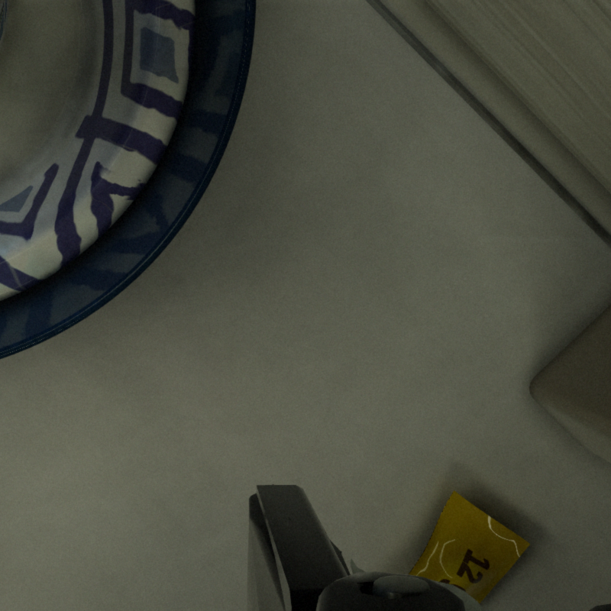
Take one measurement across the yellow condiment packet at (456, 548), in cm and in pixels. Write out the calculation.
Physical span ≈ 2.6 cm
Edge pixels: (432, 532), (499, 579)
Span in the image = sqrt((499 - 432)^2 + (579 - 532)^2) = 82 px
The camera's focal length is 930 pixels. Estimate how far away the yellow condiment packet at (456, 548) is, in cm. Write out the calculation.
Distance from the camera = focal length * physical span / span in the image = 930 * 2.6 / 82 = 29.5 cm
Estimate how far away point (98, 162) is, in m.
0.230
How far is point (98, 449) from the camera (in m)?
0.289
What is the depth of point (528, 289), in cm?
28.1
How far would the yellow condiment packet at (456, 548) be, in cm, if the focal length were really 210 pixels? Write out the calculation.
Distance from the camera = focal length * physical span / span in the image = 210 * 2.6 / 82 = 6.7 cm
